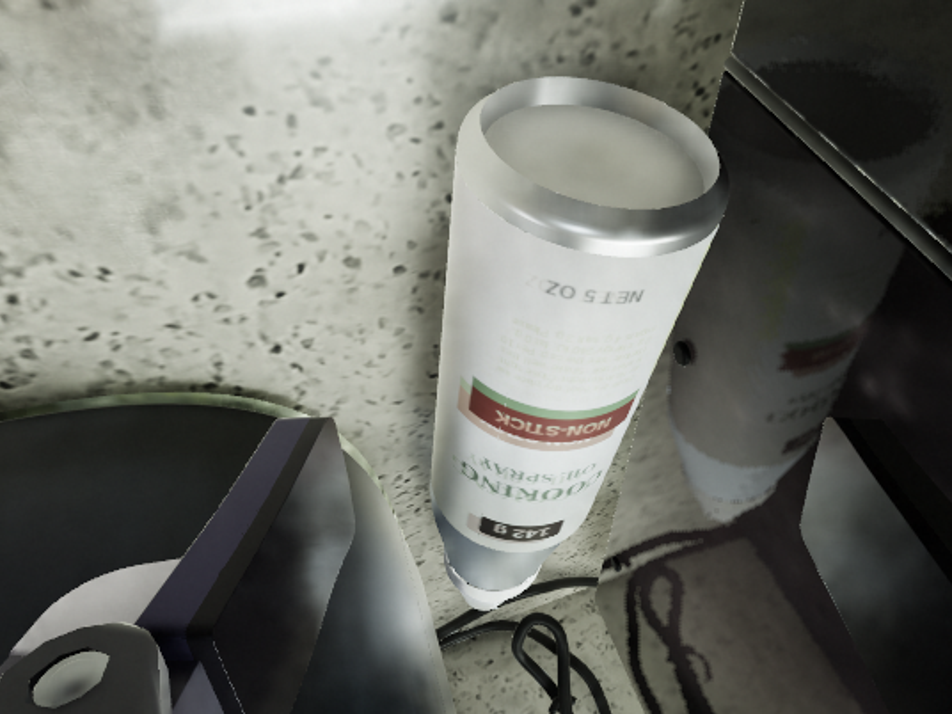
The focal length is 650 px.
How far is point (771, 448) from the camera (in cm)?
14.2
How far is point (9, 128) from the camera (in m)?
0.11
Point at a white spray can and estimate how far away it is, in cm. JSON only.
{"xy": [530, 249], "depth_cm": 11.2}
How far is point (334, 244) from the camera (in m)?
0.15
